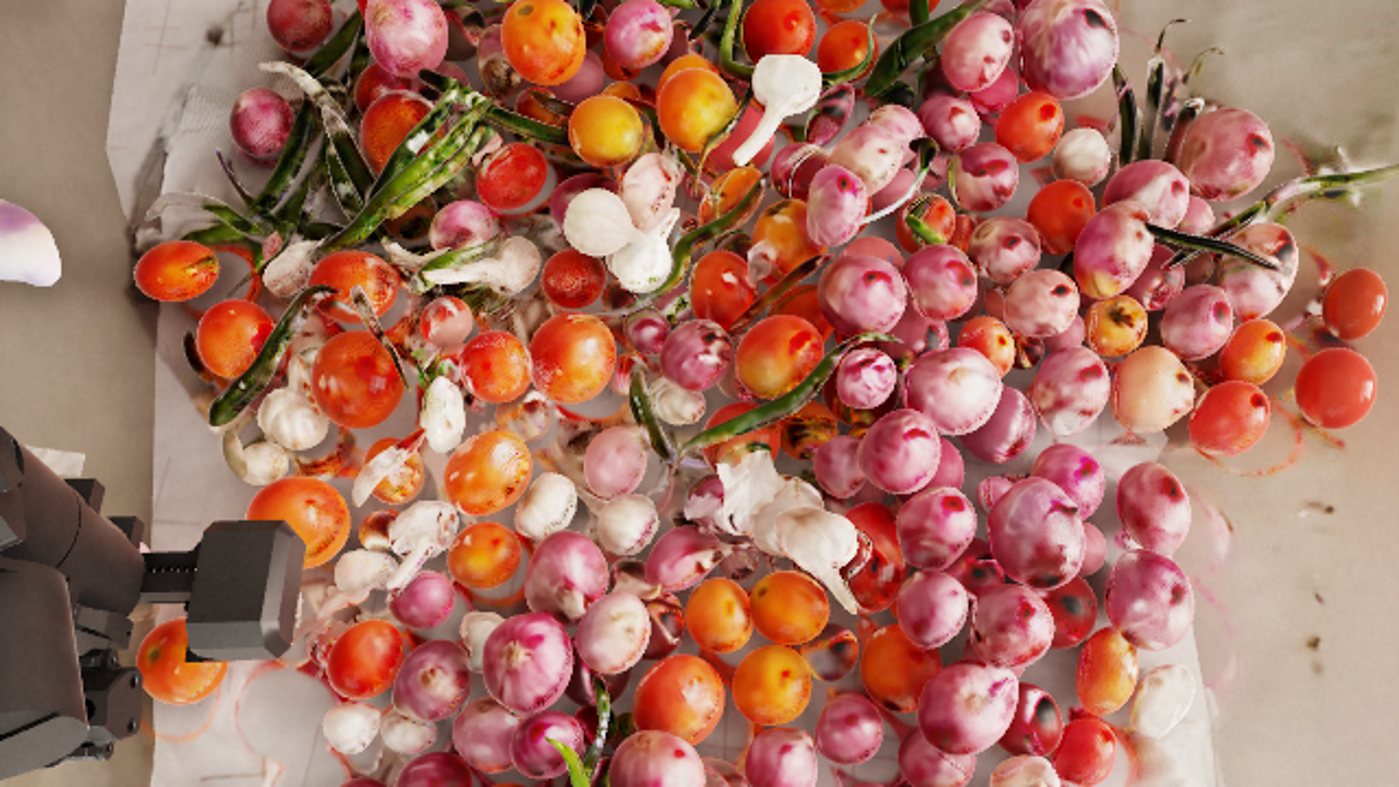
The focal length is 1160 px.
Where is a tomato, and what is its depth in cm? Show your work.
Location: (702, 99)
Edge pixels: (667, 136), (718, 77)
Span in pixels = √((718 − 667)² + (136 − 77)²) = 78 px
Actual span ≈ 4.4 cm
Depth = focal length × actual span / span in pixels = 1160 × 4.4 / 78 = 65.4 cm
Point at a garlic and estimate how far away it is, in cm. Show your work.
Location: (291, 414)
Edge pixels: (275, 391), (327, 424)
Span in pixels = √((327 − 275)² + (424 − 391)²) = 62 px
Actual span ≈ 3.4 cm
Depth = focal length × actual span / span in pixels = 1160 × 3.4 / 62 = 63.6 cm
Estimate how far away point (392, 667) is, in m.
0.630
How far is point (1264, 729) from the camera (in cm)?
63.8
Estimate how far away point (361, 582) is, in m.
0.640
